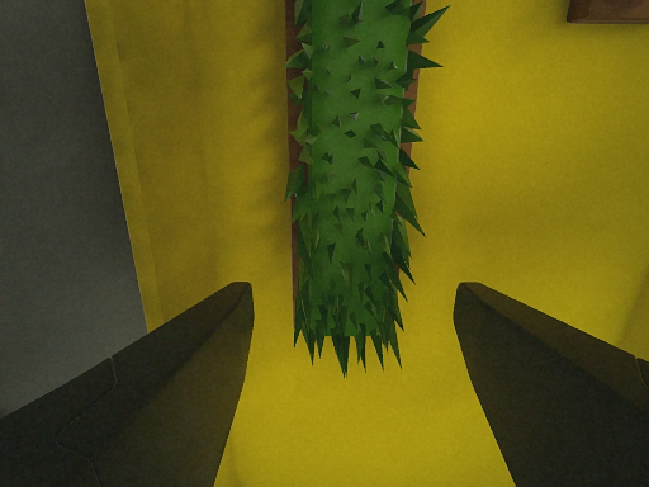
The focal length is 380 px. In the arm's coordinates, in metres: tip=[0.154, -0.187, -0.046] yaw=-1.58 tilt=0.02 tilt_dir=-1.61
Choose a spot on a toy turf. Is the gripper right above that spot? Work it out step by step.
Toy turf: at (344, 61)
Where the gripper would land: (351, 287)
Offset right in the image ≈ -0.003 m
Offset up in the image ≈ 0.050 m
Image right, in the arm's axes = (cos(yaw), sin(yaw)) = (cos(-1.58), sin(-1.58)) = (-0.009, -1.000)
Image up, in the arm's axes = (-sin(yaw), cos(yaw)) = (1.000, -0.009)
Move = offset right * image right + offset up * image up = -0.003 * (-0.009, -1.000) + 0.050 * (1.000, -0.009) = (0.050, 0.003) m
New position = tip + move = (0.154, -0.187) + (0.050, 0.003) = (0.204, -0.184) m
Length of the move = sqrt(0.050^2 + 0.003^2) = 0.050 m
Lined up (within 0.02 m)? 0.050 >= 0.02, so no
